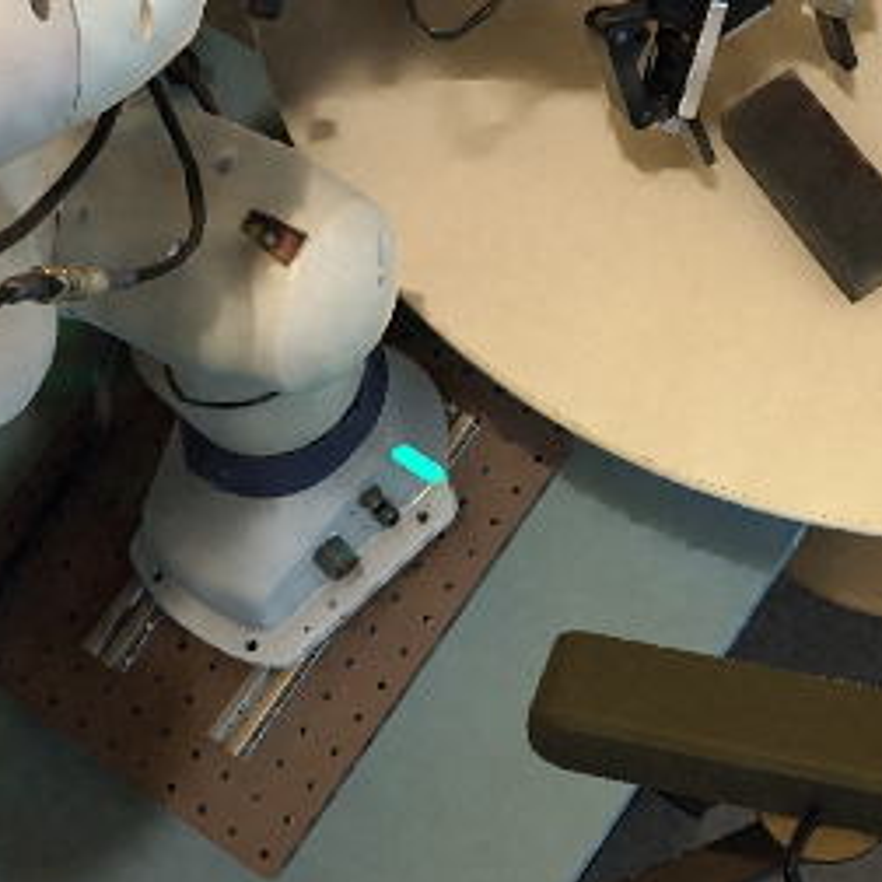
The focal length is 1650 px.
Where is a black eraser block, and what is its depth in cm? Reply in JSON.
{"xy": [845, 180], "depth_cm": 87.1}
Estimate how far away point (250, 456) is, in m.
0.927
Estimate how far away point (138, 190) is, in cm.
69.8
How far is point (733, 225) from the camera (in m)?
0.902
